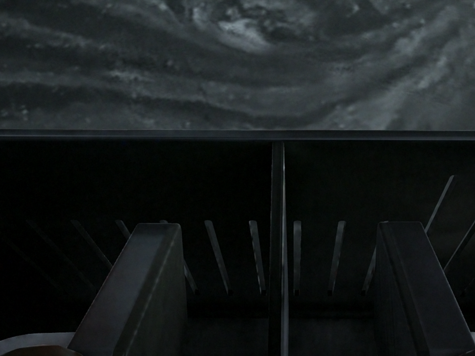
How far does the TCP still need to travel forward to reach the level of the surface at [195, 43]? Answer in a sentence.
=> The fingertips would come level with the surface at [195, 43] after a forward move of 0.165 meters.
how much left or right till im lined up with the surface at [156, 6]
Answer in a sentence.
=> The sideways correction needed to align the end effector with the surface at [156, 6] is 0.054 meters to the left.
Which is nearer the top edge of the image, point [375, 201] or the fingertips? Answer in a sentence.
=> Point [375, 201] is nearer the top of the image than the fingertips.
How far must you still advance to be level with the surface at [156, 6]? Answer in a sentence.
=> In the pointing direction, the distance still to close between the jaws and the surface at [156, 6] is 0.178 meters.
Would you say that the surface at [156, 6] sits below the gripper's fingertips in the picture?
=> No.
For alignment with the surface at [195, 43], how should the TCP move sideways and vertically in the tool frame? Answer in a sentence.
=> For the TCP to aim directly at the surface at [195, 43], the required in-plane correction is 0.037 meters to the left and 0.018 meters up.
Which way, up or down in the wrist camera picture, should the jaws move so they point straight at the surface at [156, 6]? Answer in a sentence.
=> In the gripper's camera frame, the direction toward the surface at [156, 6] is up.
